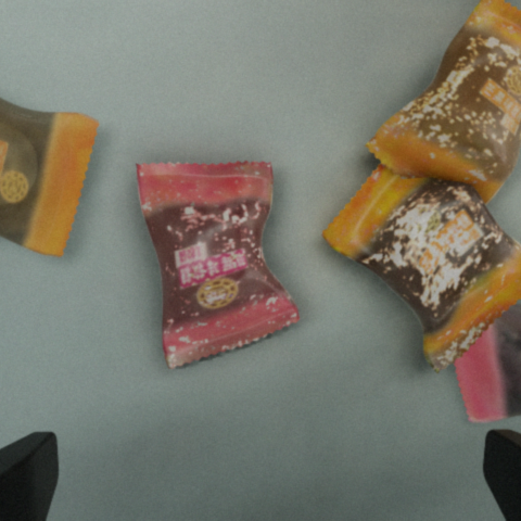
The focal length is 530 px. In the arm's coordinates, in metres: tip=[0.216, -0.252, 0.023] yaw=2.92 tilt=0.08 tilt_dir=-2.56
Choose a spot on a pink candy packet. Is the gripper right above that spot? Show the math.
Pink candy packet: at (210, 271)
Going straight down, the gripper lands at: (232, 334)
Error right in the image ~ -0.009 m
Error up in the image ~ 0.028 m
Image right, in the arm's axes = (cos(yaw), sin(yaw)) = (cos(2.92), sin(2.92)) = (-0.976, 0.220)
Image up, in the arm's axes = (-sin(yaw), cos(yaw)) = (-0.220, -0.976)
Move = error right * image right + error up * image up = -0.009 * (-0.976, 0.220) + 0.028 * (-0.220, -0.976) = (0.003, -0.029) m
Target = tip + move = (0.216, -0.252) + (0.003, -0.029) = (0.219, -0.281) m
Distance to move = sqrt(0.003**2 + (-0.029)**2) = 0.029 m
Lined up (within 0.02 m)? 0.029 >= 0.02, so no
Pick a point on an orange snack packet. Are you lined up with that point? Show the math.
Orange snack packet: at (477, 110)
Going straight down, the gripper lands at: (232, 334)
Error right in the image ~ 0.081 m
Error up in the image ~ 0.081 m
Image right, in the arm's axes = (cos(yaw), sin(yaw)) = (cos(2.92), sin(2.92)) = (-0.976, 0.220)
Image up, in the arm's axes = (-sin(yaw), cos(yaw)) = (-0.220, -0.976)
Move = error right * image right + error up * image up = 0.081 * (-0.976, 0.220) + 0.081 * (-0.220, -0.976) = (-0.097, -0.061) m
Target = tip + move = (0.216, -0.252) + (-0.097, -0.061) = (0.119, -0.313) m
Distance to move = sqrt((-0.097)**2 + (-0.061)**2) = 0.115 m
Lined up (within 0.02 m)? 0.115 >= 0.02, so no
